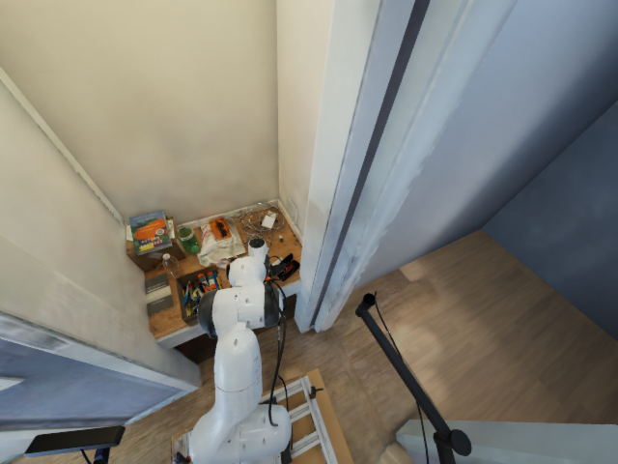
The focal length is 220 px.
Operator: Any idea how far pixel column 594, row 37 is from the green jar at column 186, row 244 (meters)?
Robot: 2.082
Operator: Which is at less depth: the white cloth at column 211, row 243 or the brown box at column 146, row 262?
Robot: brown box
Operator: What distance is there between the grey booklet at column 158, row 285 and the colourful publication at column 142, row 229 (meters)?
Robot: 0.306
